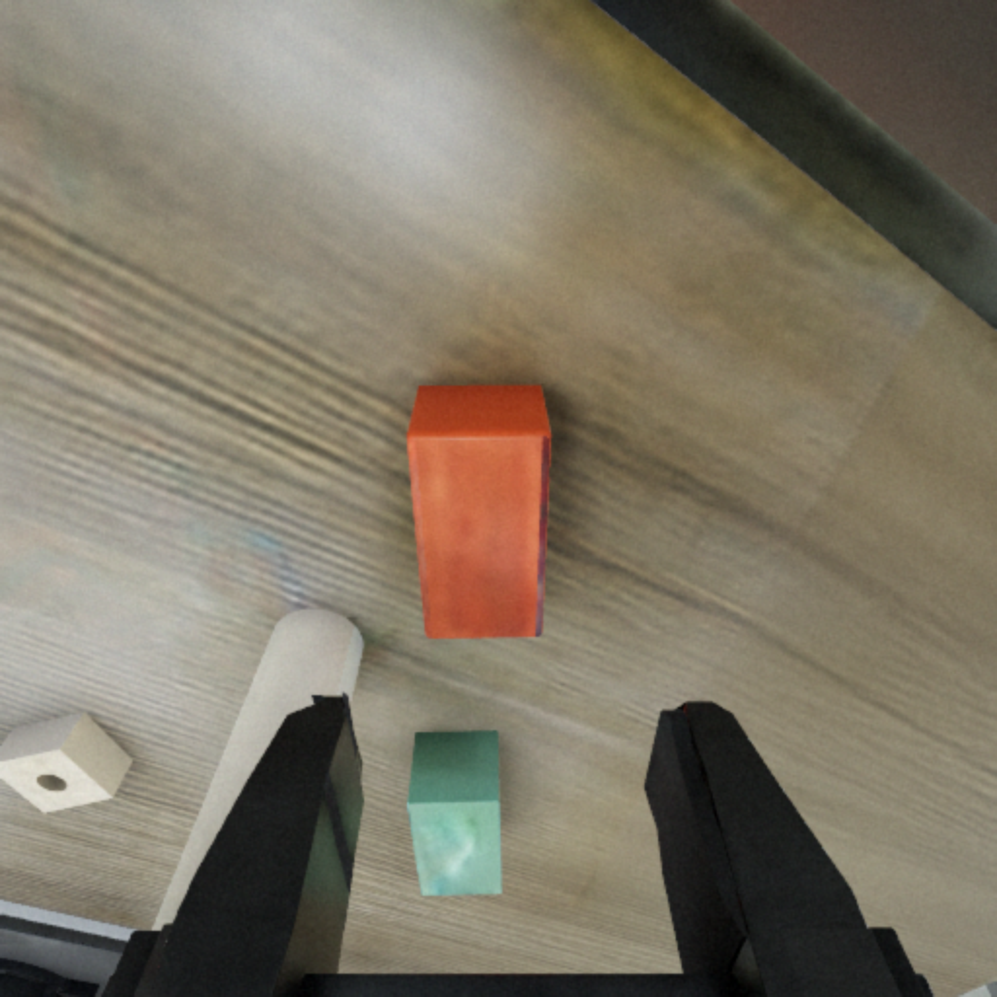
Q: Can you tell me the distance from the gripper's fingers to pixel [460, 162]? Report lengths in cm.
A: 11.3 centimetres
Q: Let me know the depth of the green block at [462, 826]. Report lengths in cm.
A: 20.9 centimetres
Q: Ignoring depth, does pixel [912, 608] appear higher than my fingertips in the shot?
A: yes
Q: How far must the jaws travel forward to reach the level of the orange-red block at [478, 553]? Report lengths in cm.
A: 4.6 centimetres
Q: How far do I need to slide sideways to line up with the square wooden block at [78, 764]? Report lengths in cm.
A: 14.3 centimetres left
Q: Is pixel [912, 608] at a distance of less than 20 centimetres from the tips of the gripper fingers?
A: yes
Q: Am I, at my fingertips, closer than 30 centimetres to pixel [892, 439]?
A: yes
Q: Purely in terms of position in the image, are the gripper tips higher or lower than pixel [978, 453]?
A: lower
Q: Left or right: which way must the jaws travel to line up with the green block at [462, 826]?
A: left
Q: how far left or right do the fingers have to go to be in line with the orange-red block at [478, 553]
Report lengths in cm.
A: 0.6 centimetres left
